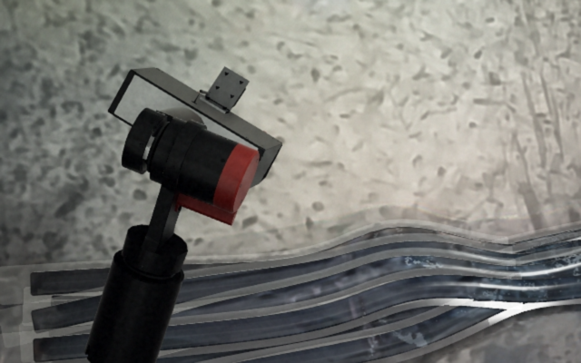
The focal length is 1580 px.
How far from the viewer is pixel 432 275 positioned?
1660mm

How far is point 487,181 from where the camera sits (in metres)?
1.711

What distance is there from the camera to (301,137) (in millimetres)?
1714

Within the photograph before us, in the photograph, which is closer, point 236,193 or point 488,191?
point 236,193

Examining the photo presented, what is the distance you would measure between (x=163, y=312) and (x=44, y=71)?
51.9cm

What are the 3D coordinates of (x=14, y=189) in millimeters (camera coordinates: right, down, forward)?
(-293, 8, 1680)

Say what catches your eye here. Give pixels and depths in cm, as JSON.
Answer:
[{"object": "long flat strap", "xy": [264, 274], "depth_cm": 165.9}]

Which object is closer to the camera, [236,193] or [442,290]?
[236,193]

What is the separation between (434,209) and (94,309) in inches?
14.81

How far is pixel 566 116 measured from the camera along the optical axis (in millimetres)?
1736

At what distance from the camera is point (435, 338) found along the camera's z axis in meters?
1.643

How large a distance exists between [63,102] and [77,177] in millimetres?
86

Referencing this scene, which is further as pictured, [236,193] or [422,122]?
[422,122]

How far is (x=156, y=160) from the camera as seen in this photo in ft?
4.031

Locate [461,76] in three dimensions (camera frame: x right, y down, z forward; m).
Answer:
(0.188, -0.115, 1.743)

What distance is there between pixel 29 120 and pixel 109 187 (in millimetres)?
114

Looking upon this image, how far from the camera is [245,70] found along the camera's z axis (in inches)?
68.16

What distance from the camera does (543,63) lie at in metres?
1.752
